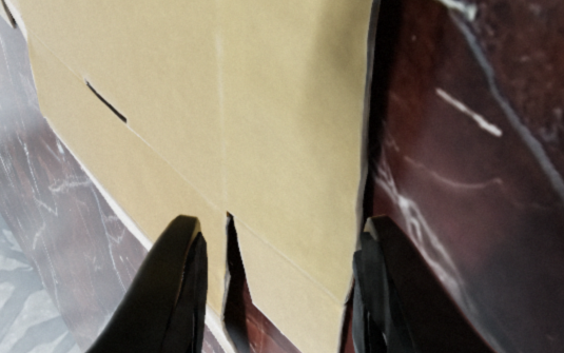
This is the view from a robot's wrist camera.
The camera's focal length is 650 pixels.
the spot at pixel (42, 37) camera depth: 26.9 centimeters
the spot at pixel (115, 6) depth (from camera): 19.7 centimeters
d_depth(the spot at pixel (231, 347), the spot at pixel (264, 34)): 11.0 centimeters
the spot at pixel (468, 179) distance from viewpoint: 13.0 centimeters
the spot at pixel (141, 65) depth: 20.1 centimeters
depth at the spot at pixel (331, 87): 13.6 centimeters
